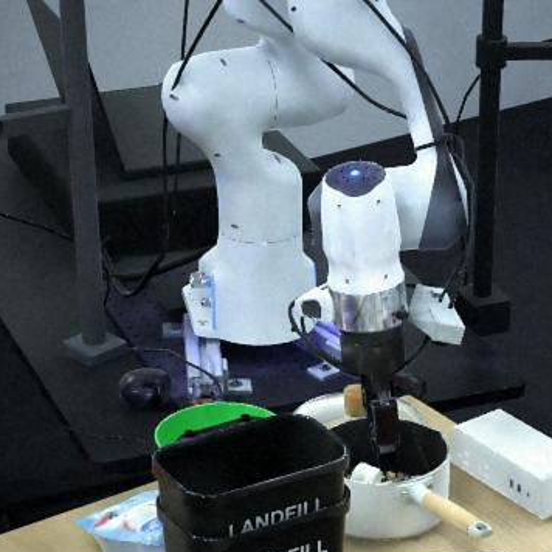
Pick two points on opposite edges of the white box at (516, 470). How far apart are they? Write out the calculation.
Physical size ≈ 9.1 cm
Edge pixels: (502, 494), (540, 432)
Size in pixels = √((540 - 502)² + (494 - 432)²) = 73 px
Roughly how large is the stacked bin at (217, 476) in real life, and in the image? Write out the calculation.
Physical size ≈ 20.1 cm
Edge pixels: (159, 496), (347, 444)
Size in pixels = √((347 - 159)² + (496 - 444)²) = 195 px
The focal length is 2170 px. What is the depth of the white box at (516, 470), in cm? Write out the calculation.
Depth = focal length × physical size / size in pixels = 2170 × 9.1 / 73 = 270.5 cm
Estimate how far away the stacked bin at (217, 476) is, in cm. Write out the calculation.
Depth = focal length × physical size / size in pixels = 2170 × 20.1 / 195 = 223.7 cm
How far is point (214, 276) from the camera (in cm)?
286.8
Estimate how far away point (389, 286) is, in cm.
242.2
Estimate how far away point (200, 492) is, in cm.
230.3
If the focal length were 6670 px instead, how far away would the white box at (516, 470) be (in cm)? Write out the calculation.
Depth = focal length × physical size / size in pixels = 6670 × 9.1 / 73 = 831.5 cm
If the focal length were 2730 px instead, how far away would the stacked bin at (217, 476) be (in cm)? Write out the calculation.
Depth = focal length × physical size / size in pixels = 2730 × 20.1 / 195 = 281.4 cm
